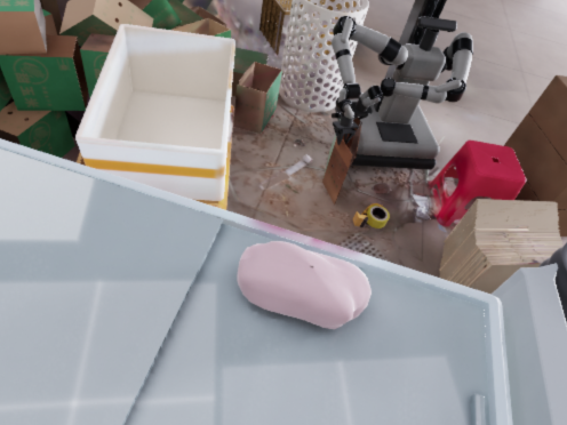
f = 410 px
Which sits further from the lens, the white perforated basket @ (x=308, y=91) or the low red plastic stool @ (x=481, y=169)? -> the white perforated basket
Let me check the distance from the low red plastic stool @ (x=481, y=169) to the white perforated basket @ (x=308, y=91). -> 1.21 metres
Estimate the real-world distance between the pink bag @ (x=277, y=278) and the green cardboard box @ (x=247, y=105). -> 1.57 metres
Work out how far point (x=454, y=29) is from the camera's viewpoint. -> 1.79 metres
